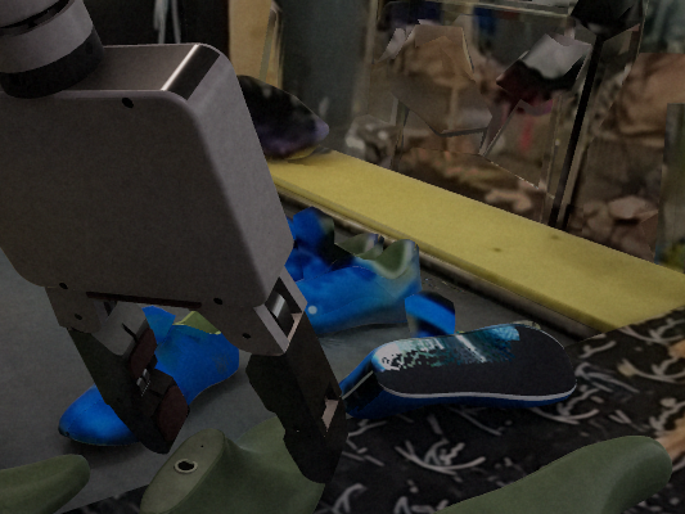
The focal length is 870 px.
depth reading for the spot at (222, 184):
37.3 cm.
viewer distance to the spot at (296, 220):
117.3 cm.
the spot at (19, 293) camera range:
112.6 cm.
